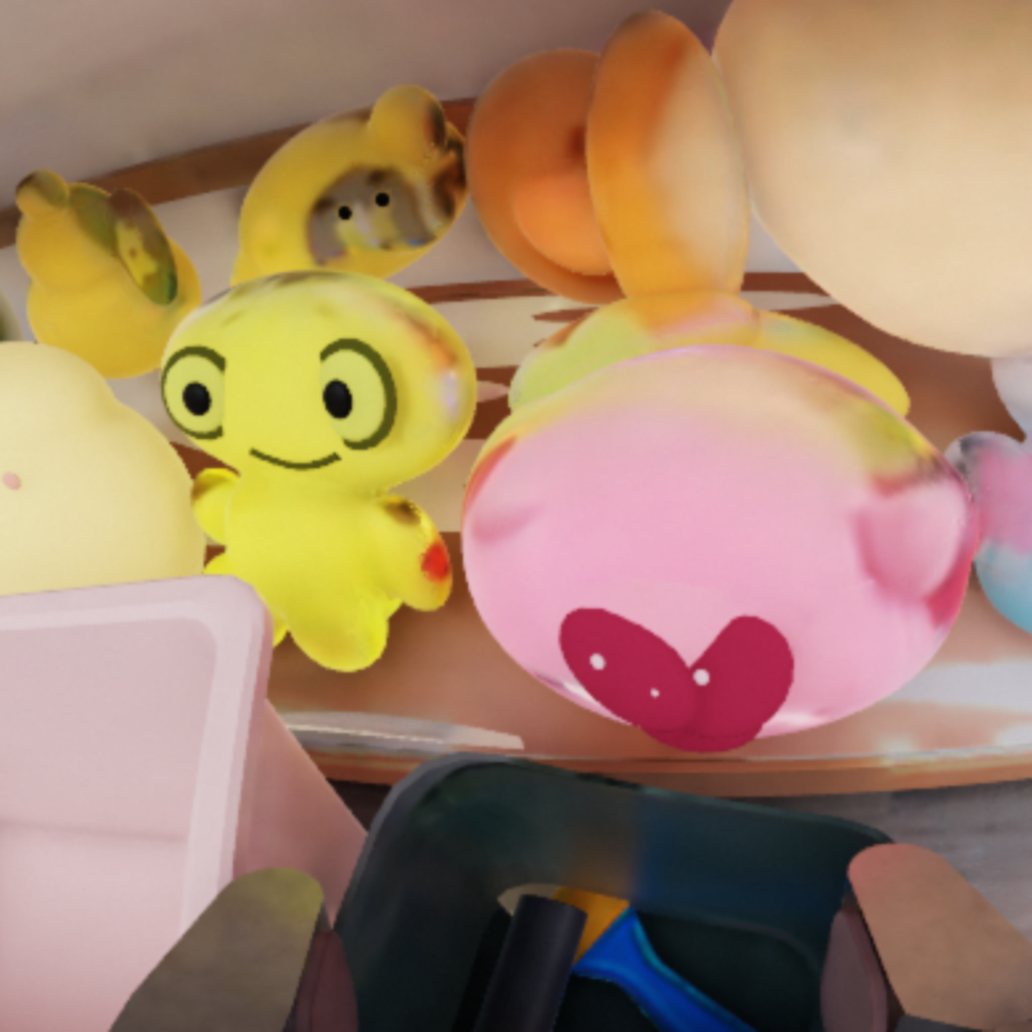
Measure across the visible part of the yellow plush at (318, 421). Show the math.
True size ≈ 15.7 cm
Edges: (318, 269), (318, 664)
Size in pixels = 664 − 269 = 395 px
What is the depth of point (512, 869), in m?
0.287
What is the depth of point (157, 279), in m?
0.377
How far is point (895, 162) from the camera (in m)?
0.223
